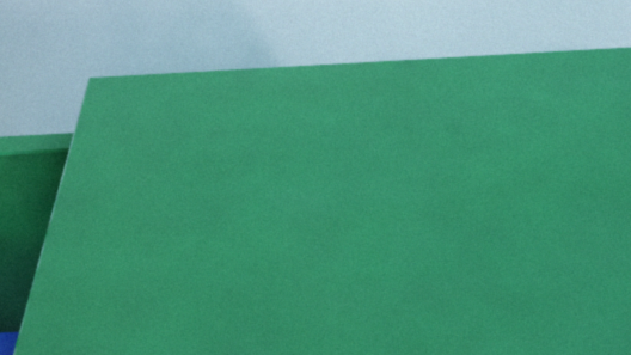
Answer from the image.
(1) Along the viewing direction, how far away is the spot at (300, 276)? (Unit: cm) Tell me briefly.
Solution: Roughly 10.2 cm from the viewpoint.
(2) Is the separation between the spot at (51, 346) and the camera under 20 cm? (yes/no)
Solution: yes
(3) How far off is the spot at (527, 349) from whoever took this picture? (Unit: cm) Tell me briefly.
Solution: Close to 9.4 cm.
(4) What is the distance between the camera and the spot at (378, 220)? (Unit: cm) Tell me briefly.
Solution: That's 10.8 cm.
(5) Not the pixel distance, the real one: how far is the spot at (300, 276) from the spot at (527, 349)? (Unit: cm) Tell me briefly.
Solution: They're about 2.2 cm apart.
